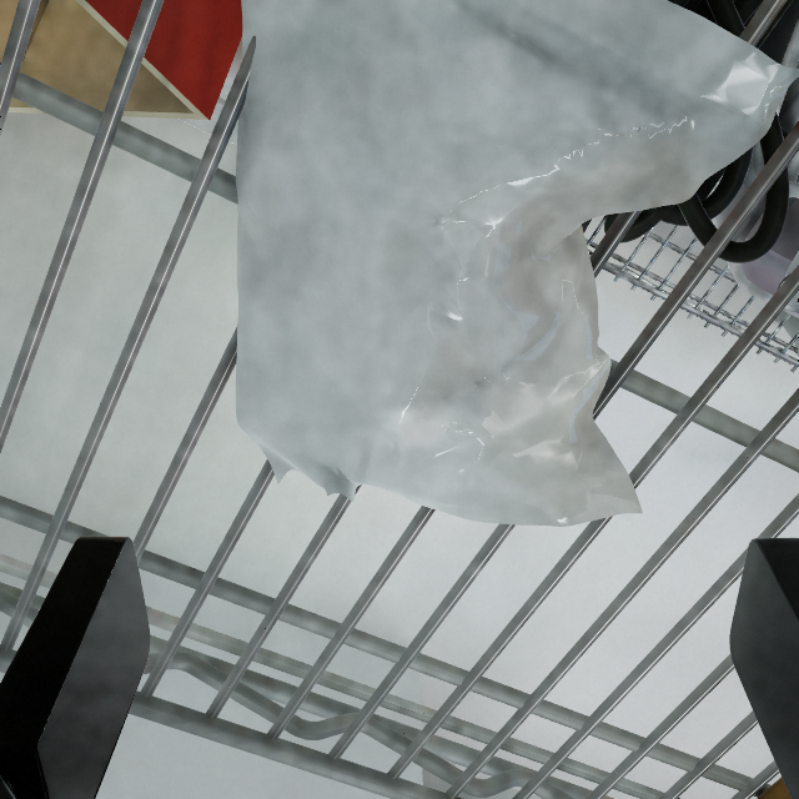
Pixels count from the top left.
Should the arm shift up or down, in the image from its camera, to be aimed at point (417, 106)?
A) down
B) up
B
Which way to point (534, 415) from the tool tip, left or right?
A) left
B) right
B
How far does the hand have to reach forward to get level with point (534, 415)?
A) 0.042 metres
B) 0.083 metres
A
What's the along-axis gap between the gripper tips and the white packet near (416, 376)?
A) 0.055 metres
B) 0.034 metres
B
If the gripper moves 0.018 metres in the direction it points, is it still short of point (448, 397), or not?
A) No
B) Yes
B
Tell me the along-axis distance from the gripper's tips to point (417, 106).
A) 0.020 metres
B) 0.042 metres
B
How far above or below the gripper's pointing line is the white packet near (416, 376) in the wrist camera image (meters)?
0.006 metres up
